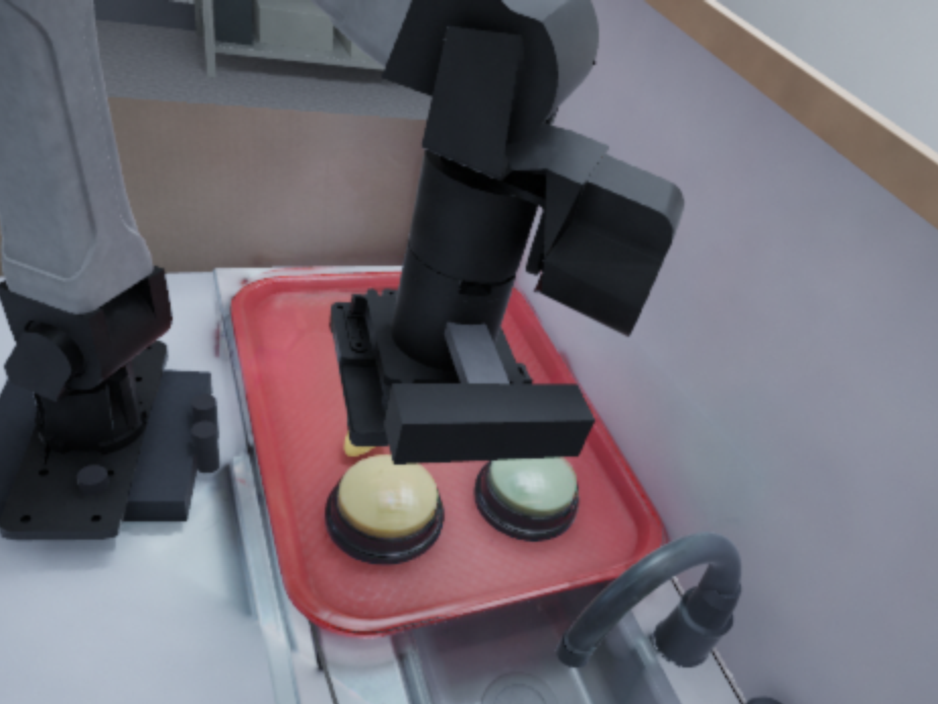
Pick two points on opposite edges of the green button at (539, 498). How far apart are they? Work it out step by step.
Real size ~ 8.4 cm
Opposite edges: (475, 502), (578, 497)
Size in pixels = sqrt((578 - 475)**2 + (502 - 497)**2) = 103 px
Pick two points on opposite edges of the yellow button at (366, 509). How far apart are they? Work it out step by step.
Real size ~ 8.9 cm
Opposite edges: (324, 509), (444, 509)
Size in pixels = 444 - 324 = 120 px
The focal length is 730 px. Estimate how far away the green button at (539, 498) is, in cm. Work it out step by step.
Distance = focal length * real size / size in pixels = 730 * 8.4 / 103 = 59.5 cm
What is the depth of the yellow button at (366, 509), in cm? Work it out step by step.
Distance = focal length * real size / size in pixels = 730 * 8.9 / 120 = 54.1 cm
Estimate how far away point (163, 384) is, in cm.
59.6
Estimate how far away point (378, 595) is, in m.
0.515
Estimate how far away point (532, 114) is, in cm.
28.3
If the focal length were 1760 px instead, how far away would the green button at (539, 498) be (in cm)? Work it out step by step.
Distance = focal length * real size / size in pixels = 1760 * 8.4 / 103 = 143.5 cm
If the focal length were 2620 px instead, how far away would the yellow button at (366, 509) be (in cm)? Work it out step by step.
Distance = focal length * real size / size in pixels = 2620 * 8.9 / 120 = 194.3 cm
